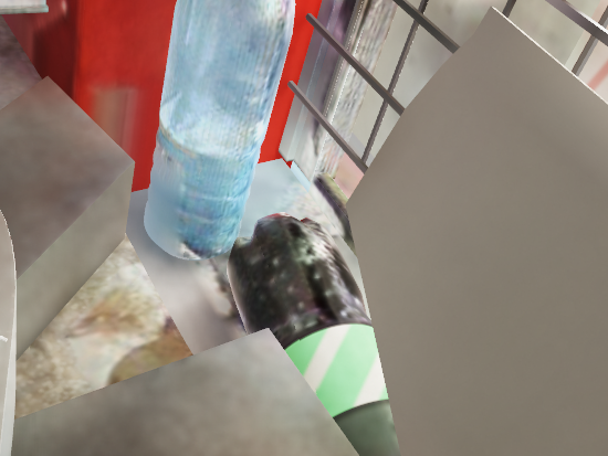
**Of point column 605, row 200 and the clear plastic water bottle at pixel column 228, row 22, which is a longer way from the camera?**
clear plastic water bottle at pixel column 228, row 22

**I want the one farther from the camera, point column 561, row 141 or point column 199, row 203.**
point column 199, row 203

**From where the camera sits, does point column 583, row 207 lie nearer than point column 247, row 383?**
Yes

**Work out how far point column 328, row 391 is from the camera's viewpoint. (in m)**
0.356

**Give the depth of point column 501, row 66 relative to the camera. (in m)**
0.251

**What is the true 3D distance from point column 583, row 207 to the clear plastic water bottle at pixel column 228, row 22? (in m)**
0.200

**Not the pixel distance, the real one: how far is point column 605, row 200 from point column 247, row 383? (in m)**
0.137

